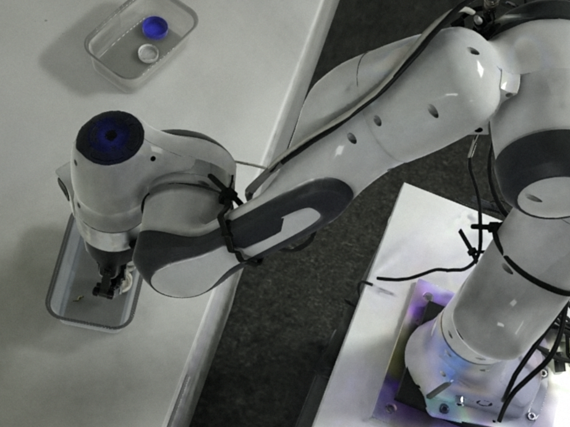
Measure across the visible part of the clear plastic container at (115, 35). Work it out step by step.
Actual size ~ 17.5 cm
Opposite edges: (100, 74), (180, 0)
Size in pixels = sqrt((180 - 100)**2 + (74 - 0)**2) = 109 px
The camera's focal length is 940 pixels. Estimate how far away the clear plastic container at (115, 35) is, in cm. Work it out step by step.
Depth = focal length * actual size / size in pixels = 940 * 17.5 / 109 = 150.9 cm
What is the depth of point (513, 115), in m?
0.833
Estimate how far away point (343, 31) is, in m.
2.743
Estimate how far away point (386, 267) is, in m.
1.545
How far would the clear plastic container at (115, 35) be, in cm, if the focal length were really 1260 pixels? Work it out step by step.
Depth = focal length * actual size / size in pixels = 1260 * 17.5 / 109 = 202.3 cm
